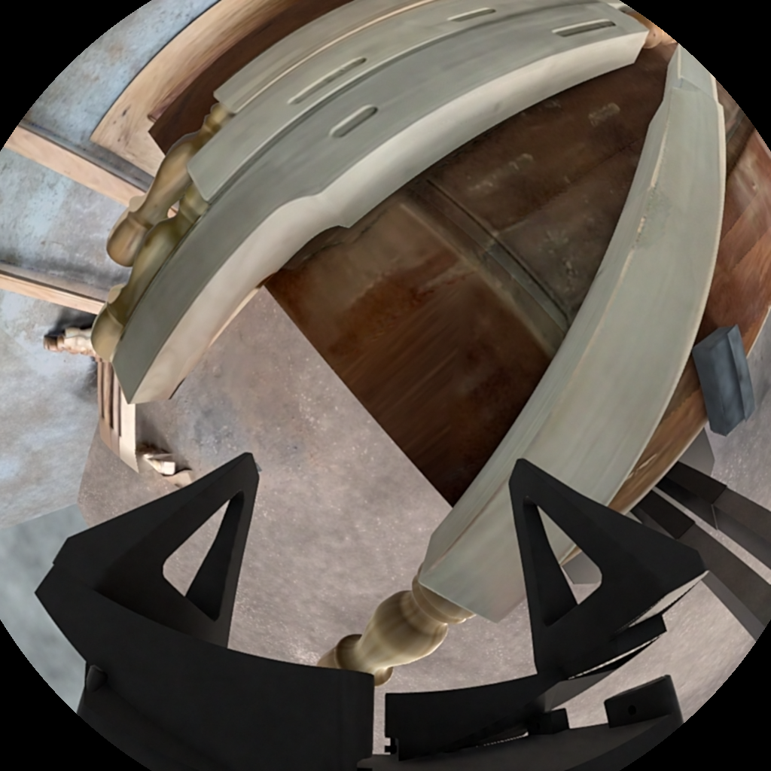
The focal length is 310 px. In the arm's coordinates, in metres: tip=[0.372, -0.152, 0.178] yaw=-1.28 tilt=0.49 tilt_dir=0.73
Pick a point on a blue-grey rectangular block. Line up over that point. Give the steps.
Blue-grey rectangular block: pixel (720, 370)
Going straight down, the gripper lands at: (421, 416)
Error right in the image: about 0.255 m
Error up in the image: about 0.048 m
Image right, in the arm's axes = (cos(yaw), sin(yaw)) = (cos(-1.28), sin(-1.28)) = (0.287, -0.958)
Image up, in the arm's axes = (-sin(yaw), cos(yaw)) = (0.958, 0.287)
Move = error right * image right + error up * image up = 0.255 * (0.287, -0.958) + 0.048 * (0.958, 0.287) = (0.119, -0.231) m
New position = tip + move = (0.372, -0.152) + (0.119, -0.231) = (0.491, -0.383) m
Length of the move = sqrt(0.119^2 + (-0.231)^2) = 0.260 m
Already lined up (within 0.02 m)? 0.260 >= 0.02, so no
